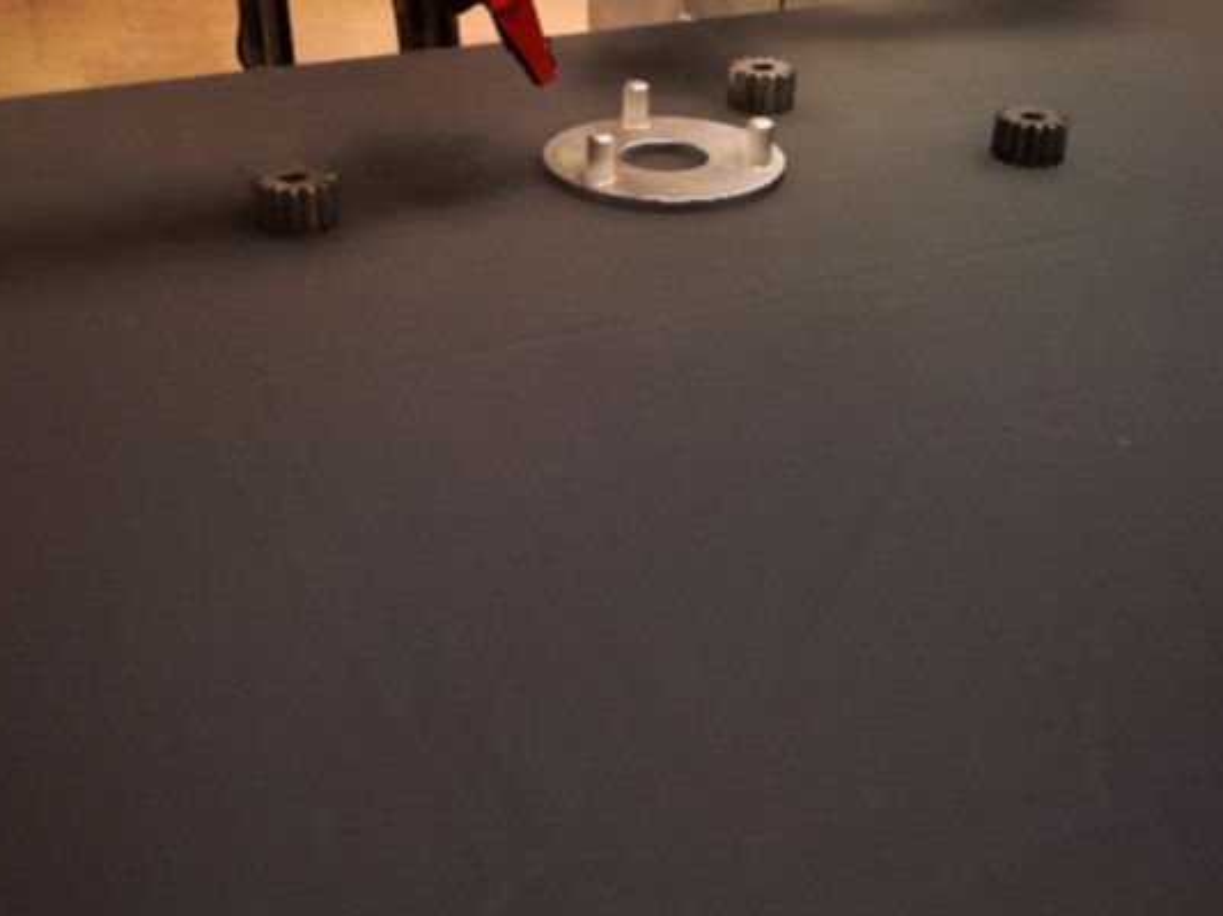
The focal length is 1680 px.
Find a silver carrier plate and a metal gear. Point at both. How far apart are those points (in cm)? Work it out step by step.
Silver carrier plate: at (728, 166), depth ≈ 94.1 cm
Metal gear: at (1022, 132), depth ≈ 96.7 cm
Difference across the image ≈ 17.1 cm
Depth difference = 96.7 - 94.1 = 2.6 cm
Straight-line distance = sqrt(difference across the image^2 + depth difference^2) = sqrt(17.1^2 + 2.6^2) = 17.3 cm
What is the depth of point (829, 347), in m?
0.762
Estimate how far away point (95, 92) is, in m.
1.041
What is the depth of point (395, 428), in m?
0.684
